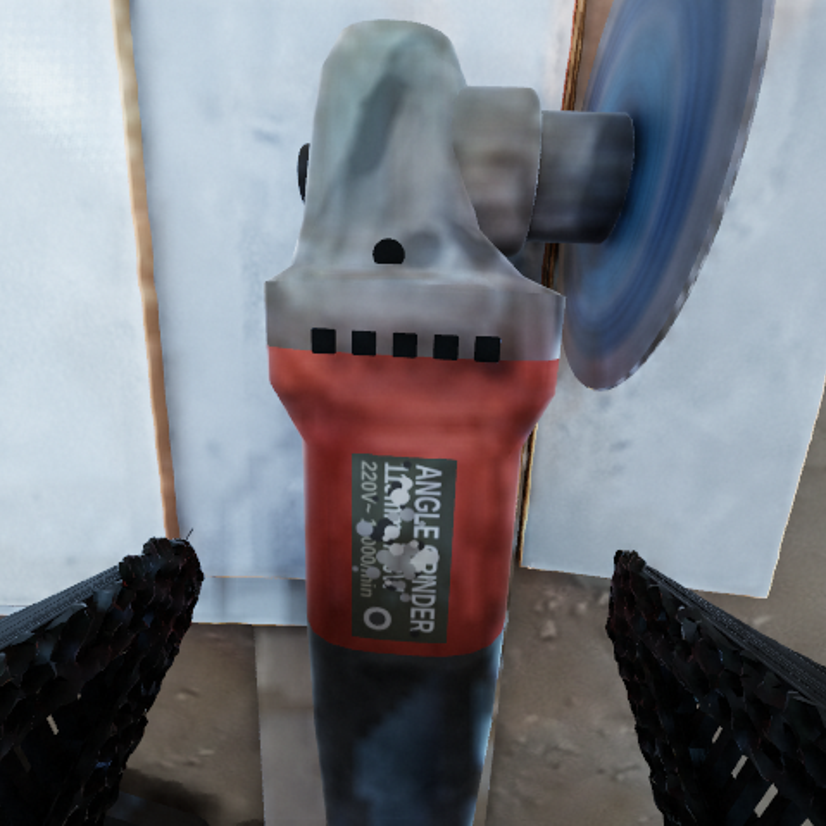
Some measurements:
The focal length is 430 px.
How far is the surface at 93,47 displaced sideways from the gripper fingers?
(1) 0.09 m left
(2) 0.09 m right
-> (1)
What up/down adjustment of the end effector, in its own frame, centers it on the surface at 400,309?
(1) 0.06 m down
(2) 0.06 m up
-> (2)
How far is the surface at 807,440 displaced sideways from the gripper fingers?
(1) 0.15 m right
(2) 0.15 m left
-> (1)
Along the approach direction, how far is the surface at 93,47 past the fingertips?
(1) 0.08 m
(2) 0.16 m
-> (1)
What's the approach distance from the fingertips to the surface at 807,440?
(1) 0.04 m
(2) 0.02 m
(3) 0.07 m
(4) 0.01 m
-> (3)
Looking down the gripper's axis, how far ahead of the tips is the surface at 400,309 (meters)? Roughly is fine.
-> 0.01 m.
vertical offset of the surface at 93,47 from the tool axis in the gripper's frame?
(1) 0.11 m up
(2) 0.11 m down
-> (1)
